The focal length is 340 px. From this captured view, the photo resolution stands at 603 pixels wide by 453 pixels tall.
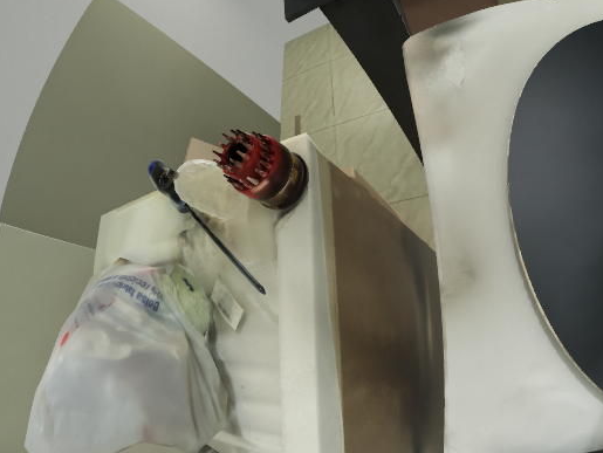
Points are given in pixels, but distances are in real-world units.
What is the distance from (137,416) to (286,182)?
23.9 centimetres

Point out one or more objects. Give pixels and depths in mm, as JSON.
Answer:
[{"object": "white plastic bag", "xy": [89, 413], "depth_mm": 215}, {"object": "white paper slip", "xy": [234, 309], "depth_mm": 370}, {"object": "translucent rounded cover", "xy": [194, 179], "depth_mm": 293}, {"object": "long screwdriver", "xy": [159, 169], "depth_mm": 398}]

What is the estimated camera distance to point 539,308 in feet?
0.752

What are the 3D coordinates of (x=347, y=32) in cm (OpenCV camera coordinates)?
(8.9, -39.3, 60.1)

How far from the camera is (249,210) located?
0.333 meters

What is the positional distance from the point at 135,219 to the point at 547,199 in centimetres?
51.1

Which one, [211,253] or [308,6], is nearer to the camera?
[211,253]

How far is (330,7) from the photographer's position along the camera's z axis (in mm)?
542

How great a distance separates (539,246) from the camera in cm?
23.3

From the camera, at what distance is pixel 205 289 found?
1.314 ft

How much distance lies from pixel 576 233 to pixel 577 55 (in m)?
0.197

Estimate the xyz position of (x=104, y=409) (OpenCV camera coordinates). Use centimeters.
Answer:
(-16.5, 15.0, 21.9)

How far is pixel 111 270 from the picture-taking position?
432 mm

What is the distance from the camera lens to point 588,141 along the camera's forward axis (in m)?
0.222

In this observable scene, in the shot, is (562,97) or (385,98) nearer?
(562,97)

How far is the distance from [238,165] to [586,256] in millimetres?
294

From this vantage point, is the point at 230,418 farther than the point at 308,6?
No

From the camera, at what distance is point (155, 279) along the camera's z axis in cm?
37.0
